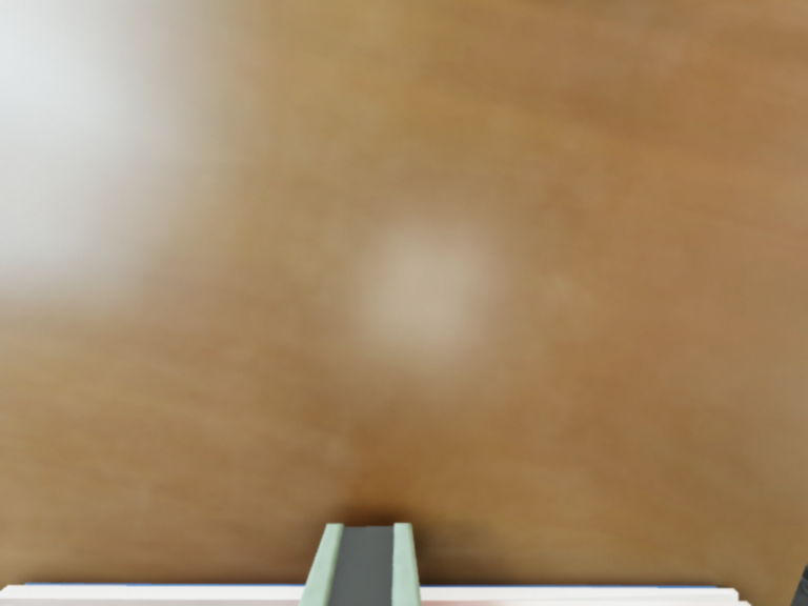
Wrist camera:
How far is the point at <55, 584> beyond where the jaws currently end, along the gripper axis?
0.5 cm

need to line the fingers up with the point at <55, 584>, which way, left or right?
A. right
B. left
B

